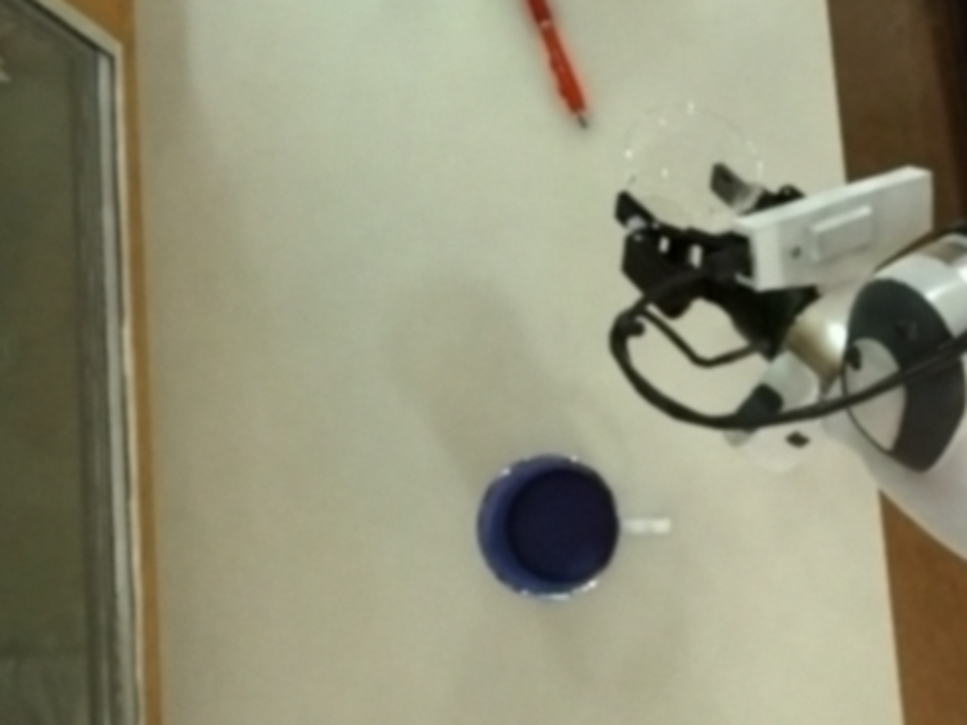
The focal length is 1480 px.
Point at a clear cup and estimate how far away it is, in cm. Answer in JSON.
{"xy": [696, 149], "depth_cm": 101.5}
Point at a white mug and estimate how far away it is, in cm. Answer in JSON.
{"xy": [543, 509], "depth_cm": 108.8}
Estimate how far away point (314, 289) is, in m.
1.12
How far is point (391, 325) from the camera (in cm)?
111.7
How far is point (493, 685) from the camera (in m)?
1.08
